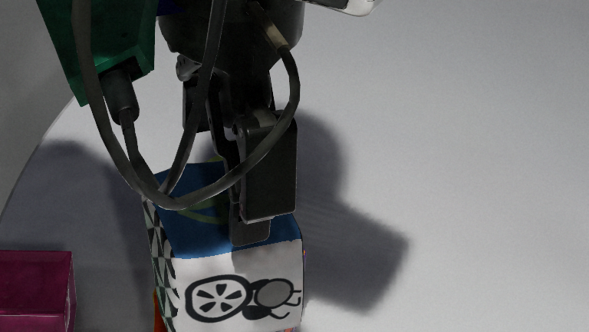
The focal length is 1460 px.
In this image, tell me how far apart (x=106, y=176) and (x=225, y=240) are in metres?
0.28

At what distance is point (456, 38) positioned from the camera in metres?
1.22

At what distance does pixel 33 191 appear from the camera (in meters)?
1.07

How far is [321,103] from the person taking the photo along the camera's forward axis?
1153 millimetres

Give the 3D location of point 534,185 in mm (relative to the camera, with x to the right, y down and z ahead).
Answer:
(182, 15, 1100)

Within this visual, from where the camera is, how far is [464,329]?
3.267ft

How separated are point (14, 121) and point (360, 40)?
24.10 inches

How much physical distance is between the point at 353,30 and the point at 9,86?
0.57 metres

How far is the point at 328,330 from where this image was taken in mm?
989

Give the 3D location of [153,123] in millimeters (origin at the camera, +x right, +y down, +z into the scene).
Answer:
(-109, -33, 1125)

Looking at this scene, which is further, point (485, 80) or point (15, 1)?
point (15, 1)

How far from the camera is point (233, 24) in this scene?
70.4 centimetres

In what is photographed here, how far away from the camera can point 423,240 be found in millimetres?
1053

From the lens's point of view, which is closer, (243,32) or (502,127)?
(243,32)

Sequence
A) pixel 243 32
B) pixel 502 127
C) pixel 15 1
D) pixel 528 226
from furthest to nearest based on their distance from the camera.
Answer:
pixel 15 1
pixel 502 127
pixel 528 226
pixel 243 32

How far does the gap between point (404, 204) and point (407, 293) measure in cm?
8.6

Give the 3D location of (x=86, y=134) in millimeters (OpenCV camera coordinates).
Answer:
(-159, -24, 1112)

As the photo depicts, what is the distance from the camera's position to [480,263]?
1.04m

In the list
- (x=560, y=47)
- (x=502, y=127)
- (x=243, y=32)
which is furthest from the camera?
(x=560, y=47)

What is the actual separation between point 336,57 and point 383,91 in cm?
5.5

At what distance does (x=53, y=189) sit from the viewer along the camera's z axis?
1068mm

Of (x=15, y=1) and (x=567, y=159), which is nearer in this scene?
(x=567, y=159)

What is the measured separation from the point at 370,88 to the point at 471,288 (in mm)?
217
